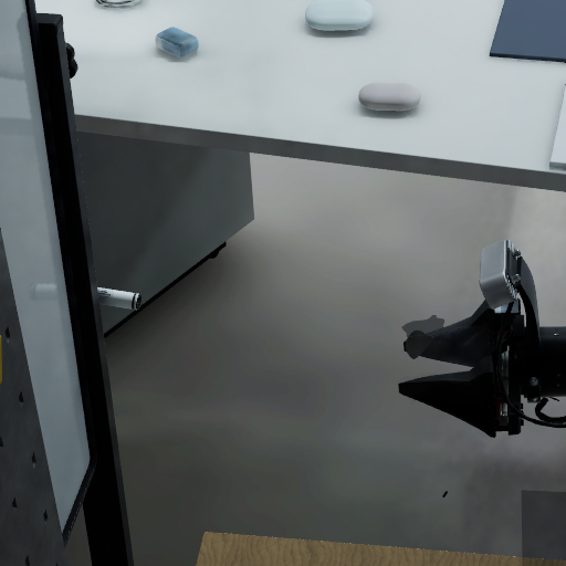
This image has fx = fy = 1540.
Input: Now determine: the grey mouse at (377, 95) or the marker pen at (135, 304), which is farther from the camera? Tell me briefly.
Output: Probably the grey mouse.
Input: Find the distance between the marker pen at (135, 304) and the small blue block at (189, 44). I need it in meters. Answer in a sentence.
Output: My estimate is 0.62 m.
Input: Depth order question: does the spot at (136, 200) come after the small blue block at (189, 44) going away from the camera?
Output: yes
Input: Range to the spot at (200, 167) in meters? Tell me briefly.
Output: 2.73 m or so.
